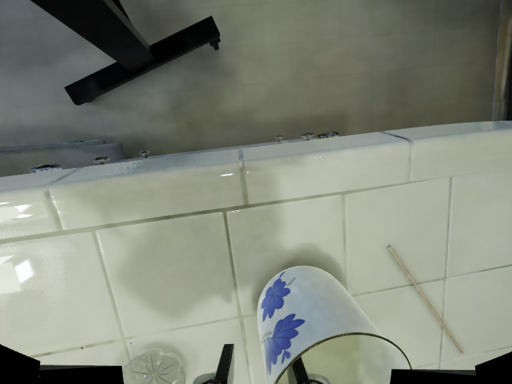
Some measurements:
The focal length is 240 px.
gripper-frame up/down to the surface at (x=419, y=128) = Up by 19.0 cm
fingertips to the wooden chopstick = 18.4 cm
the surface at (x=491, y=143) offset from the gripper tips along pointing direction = 5.4 cm
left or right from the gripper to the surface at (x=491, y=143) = Right
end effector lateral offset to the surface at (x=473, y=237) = Right by 22.5 cm
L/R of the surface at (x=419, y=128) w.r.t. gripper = Right
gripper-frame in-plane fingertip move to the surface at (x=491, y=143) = Right by 22.3 cm; up by 16.4 cm
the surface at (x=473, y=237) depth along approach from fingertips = 8.3 cm
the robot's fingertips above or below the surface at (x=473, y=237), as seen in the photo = Below
